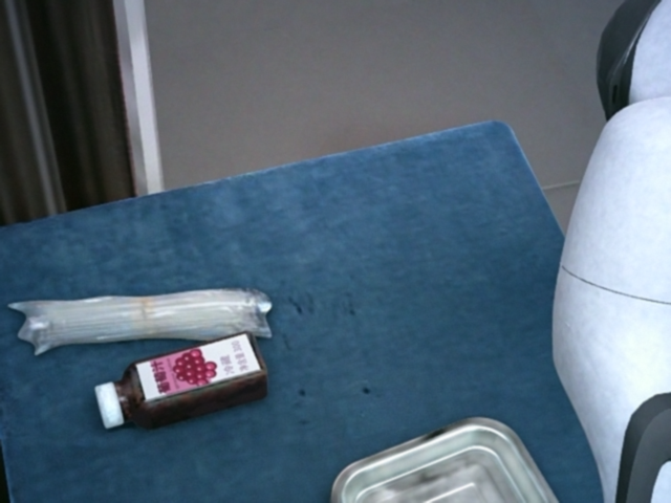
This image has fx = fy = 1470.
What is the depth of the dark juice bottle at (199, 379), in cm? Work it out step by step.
Real size ≈ 13.6 cm
Endpoints: (119, 402), (264, 362)
Size in the image = √((264 - 119)² + (402 - 362)²) = 150 px
Distance from the camera = focal length · real size / size in the image = 1470 · 13.6 / 150 = 133.3 cm
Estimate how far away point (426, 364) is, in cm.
140.5
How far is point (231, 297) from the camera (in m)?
1.430
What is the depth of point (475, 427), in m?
1.341
